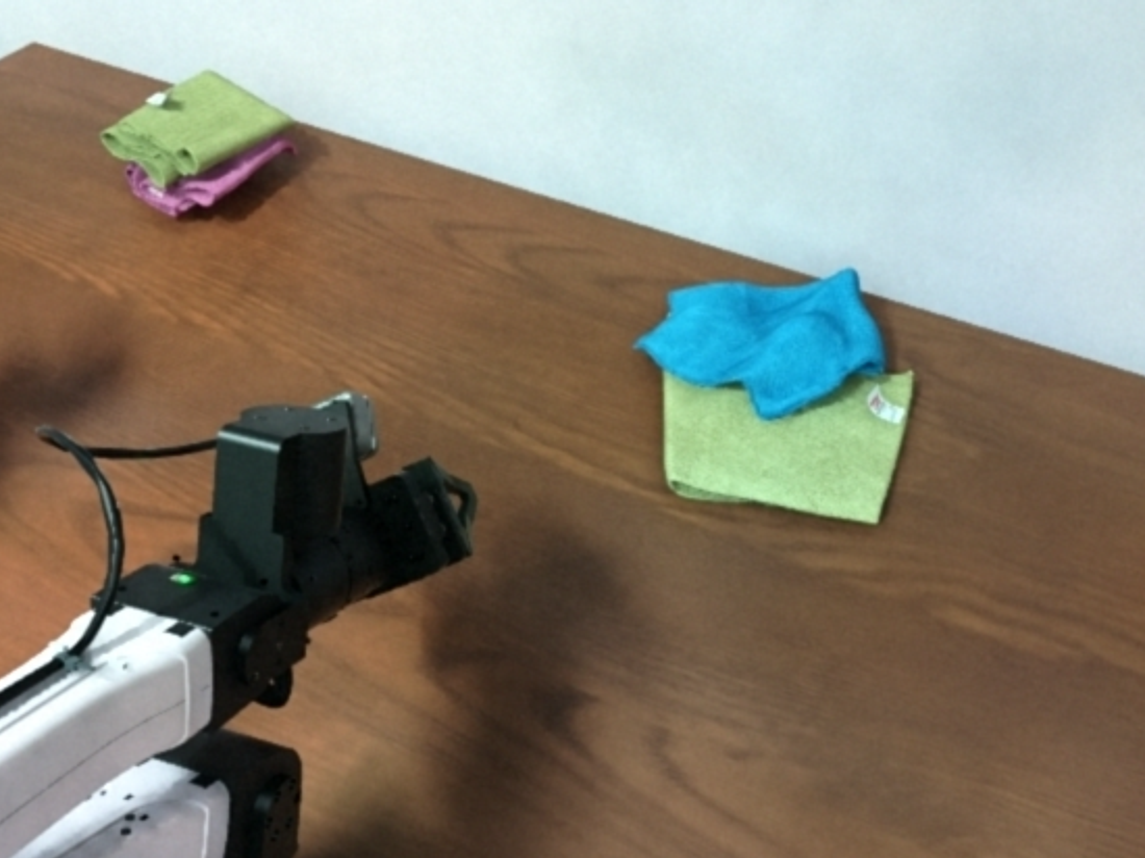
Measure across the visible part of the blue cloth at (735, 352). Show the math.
True size ≈ 20.2 cm
Edge pixels: (655, 361), (880, 336)
Apparent size = √((880 - 655)² + (361 - 336)²) = 226 px
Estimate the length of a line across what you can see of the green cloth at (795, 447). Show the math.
True size ≈ 19.9 cm
Edge pixels: (664, 447), (899, 447)
Apparent size = 899 - 664 = 235 px
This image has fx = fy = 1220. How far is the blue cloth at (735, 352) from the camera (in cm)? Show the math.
Depth = focal length · true size / apparent size = 1220 · 20.2 / 226 = 109.0 cm
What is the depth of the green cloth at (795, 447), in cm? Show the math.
Depth = focal length · true size / apparent size = 1220 · 19.9 / 235 = 103.3 cm
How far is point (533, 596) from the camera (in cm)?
92.0
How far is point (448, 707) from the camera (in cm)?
85.0
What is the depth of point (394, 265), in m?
1.223
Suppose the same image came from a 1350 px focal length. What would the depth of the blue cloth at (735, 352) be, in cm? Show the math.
Depth = focal length · true size / apparent size = 1350 · 20.2 / 226 = 120.7 cm
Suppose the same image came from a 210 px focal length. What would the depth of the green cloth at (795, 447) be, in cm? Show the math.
Depth = focal length · true size / apparent size = 210 · 19.9 / 235 = 17.8 cm
